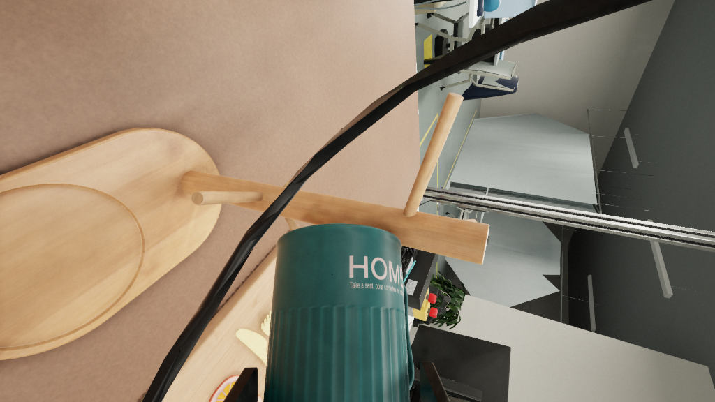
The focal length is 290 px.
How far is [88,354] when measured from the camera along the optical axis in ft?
0.84

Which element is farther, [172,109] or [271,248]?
[271,248]

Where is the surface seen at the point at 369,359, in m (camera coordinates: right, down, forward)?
(0.006, 0.073, 0.137)

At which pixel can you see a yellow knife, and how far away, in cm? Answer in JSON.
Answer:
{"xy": [244, 336], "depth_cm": 39.4}

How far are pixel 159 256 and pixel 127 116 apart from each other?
13.0cm

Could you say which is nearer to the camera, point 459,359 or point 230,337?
point 230,337

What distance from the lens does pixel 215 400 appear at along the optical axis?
0.36m

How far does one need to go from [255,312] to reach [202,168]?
0.709ft

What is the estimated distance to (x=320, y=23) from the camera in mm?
452

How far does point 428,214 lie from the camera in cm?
19.0

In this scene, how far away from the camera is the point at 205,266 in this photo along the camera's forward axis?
0.35m

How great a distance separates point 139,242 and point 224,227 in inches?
3.92

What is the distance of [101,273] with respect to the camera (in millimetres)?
245

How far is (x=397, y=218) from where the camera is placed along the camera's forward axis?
0.19 metres

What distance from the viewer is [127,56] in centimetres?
24.4

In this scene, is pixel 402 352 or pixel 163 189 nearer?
pixel 402 352

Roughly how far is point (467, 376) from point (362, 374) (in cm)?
97.9

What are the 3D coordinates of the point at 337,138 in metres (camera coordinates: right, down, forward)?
(-0.005, -0.017, 0.080)
